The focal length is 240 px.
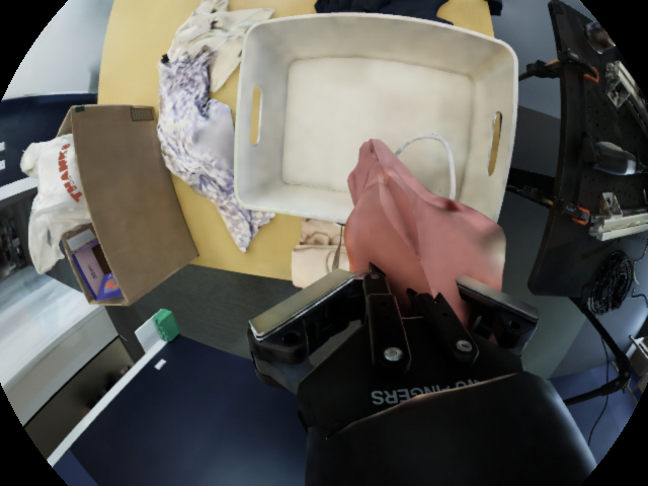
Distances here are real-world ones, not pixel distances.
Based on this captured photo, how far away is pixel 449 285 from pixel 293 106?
1.461 ft

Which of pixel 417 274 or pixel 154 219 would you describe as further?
pixel 154 219

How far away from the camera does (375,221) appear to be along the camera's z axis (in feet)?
0.449

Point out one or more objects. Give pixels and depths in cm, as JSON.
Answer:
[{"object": "pinkish red cloth", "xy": [418, 260], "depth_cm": 10.6}, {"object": "purple patterned clothing", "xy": [180, 131], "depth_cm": 44.1}]

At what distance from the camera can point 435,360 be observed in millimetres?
69

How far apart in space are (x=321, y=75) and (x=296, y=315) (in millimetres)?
456

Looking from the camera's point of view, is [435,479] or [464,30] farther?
[464,30]

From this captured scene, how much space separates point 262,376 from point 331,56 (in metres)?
0.493

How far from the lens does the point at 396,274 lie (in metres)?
0.120

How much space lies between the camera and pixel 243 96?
29.4cm

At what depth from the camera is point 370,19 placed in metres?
0.219

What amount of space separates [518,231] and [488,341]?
1.469 meters

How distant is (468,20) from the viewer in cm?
27.2

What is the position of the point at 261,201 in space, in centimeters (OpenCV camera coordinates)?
(-9.7, -6.4, 36.9)

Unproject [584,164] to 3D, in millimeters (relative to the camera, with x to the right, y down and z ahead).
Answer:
(446, -134, 225)

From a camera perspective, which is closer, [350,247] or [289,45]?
[350,247]

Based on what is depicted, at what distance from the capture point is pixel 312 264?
1.443ft

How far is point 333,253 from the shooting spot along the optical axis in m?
0.420
